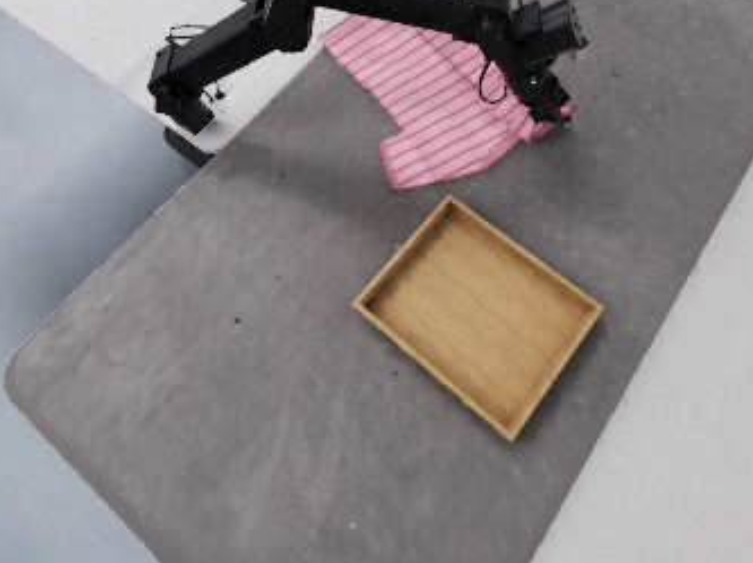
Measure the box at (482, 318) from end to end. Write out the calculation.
Real size ≈ 28.9 cm
Endpoints: (394, 255), (558, 374)
Size in pixels = sqrt((558 - 394)^2 + (374 - 255)^2) = 203 px
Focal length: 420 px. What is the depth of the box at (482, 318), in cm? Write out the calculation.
Depth = focal length * real size / size in pixels = 420 * 28.9 / 203 = 59.8 cm
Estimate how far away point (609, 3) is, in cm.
86.6
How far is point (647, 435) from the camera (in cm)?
49.5
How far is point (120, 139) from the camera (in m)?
1.66
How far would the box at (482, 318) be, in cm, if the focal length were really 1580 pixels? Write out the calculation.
Depth = focal length * real size / size in pixels = 1580 * 28.9 / 203 = 224.9 cm
